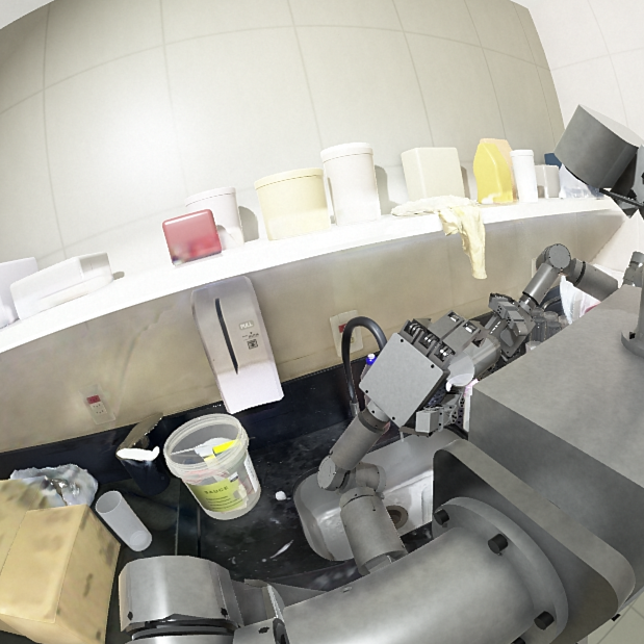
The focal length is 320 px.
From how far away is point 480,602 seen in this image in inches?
4.05

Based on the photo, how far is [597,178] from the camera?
0.137 m

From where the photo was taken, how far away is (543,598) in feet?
0.297

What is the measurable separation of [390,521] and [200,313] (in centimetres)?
52.7

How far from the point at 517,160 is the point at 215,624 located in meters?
0.919

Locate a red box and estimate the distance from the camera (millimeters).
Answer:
[181,243], 478 millimeters

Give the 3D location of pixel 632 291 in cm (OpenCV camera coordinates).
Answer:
(37.0, -3.6, 26.0)

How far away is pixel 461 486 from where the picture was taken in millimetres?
167

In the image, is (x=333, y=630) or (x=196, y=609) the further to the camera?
(x=196, y=609)

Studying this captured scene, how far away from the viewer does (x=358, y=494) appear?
17.82 inches

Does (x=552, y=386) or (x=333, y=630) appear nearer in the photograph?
(x=333, y=630)

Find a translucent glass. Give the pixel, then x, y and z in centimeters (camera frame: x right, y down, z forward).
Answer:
[139, 538], at (-39.4, 46.6, 51.2)

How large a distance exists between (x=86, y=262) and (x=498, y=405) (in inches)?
23.93

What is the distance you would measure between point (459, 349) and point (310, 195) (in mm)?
333

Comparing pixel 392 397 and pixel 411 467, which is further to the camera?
pixel 411 467

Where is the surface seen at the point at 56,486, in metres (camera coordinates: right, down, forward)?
(-0.727, 0.450, 0.595)

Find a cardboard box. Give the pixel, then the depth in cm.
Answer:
(74, 546), 37.8 cm

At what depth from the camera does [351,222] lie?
568 millimetres

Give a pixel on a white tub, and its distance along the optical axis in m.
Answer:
(359,174), 0.532 m

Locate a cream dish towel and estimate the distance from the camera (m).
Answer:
[468,210], 0.524 m

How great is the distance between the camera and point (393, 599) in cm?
11.7

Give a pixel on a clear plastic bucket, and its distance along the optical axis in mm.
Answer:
[229, 497], 597 mm

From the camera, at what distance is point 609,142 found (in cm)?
11.5
